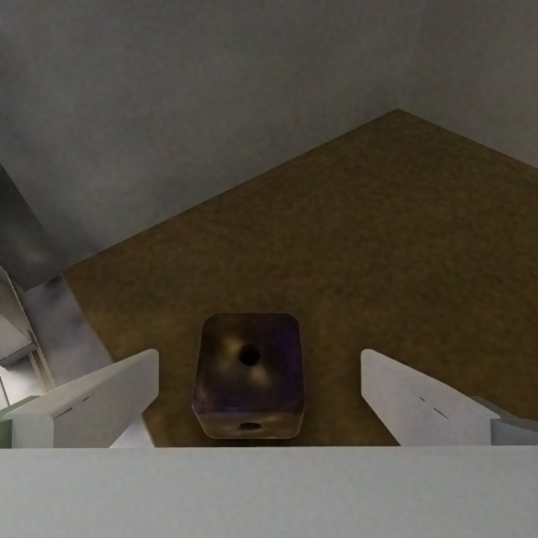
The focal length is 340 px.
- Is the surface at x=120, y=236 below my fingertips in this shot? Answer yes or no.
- no
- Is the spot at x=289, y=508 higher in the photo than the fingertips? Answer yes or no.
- no
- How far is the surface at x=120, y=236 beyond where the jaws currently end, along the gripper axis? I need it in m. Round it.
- 0.06 metres
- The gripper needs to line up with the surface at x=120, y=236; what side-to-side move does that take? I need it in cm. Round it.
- left: 8 centimetres
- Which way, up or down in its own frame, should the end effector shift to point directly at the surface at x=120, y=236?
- up
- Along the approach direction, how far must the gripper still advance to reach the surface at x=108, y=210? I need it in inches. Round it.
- 2 inches
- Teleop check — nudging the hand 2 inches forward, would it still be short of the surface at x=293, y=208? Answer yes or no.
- yes
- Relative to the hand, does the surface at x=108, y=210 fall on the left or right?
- left
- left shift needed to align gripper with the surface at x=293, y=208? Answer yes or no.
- no
